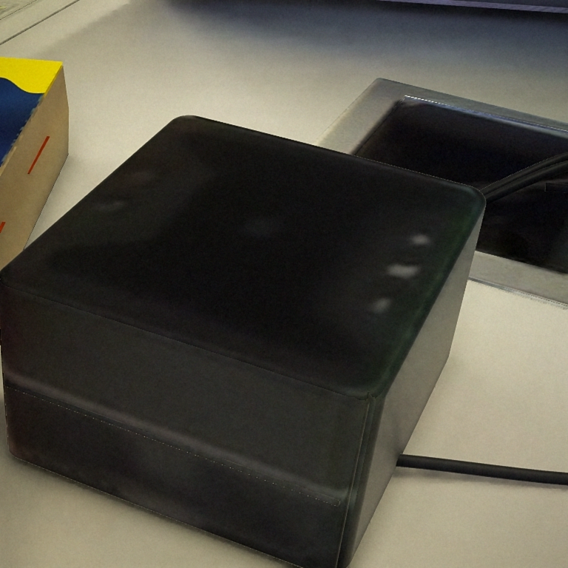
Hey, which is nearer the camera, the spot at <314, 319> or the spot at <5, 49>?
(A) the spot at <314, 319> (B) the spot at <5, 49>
(A)
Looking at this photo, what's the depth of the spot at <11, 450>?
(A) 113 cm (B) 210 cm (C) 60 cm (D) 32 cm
(D)
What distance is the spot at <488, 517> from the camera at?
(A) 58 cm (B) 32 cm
(B)
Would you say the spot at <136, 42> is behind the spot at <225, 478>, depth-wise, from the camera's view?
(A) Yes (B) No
(A)
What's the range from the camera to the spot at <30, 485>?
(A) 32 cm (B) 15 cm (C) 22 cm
(A)
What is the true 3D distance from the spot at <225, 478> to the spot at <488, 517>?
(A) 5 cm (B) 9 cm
(B)
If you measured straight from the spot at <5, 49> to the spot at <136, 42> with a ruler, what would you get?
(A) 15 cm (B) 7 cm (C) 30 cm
(B)
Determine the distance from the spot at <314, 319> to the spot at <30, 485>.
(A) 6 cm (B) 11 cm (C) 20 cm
(B)
